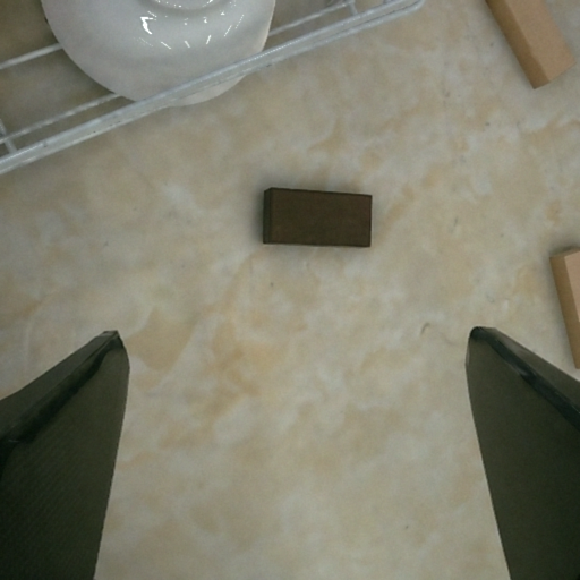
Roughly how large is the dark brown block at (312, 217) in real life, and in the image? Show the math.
Real span ≈ 6.1 cm
Edge pixels: (262, 215), (371, 220)
Span in the image = sqrt((371 - 262)^2 + (220 - 215)^2) = 109 px
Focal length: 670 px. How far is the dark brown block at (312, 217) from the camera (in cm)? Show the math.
Depth = focal length * real span / span in the image = 670 * 6.1 / 109 = 37.5 cm
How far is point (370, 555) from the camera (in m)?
0.394
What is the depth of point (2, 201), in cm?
33.2
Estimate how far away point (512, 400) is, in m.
0.119
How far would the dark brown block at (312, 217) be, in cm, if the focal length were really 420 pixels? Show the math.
Depth = focal length * real span / span in the image = 420 * 6.1 / 109 = 23.5 cm
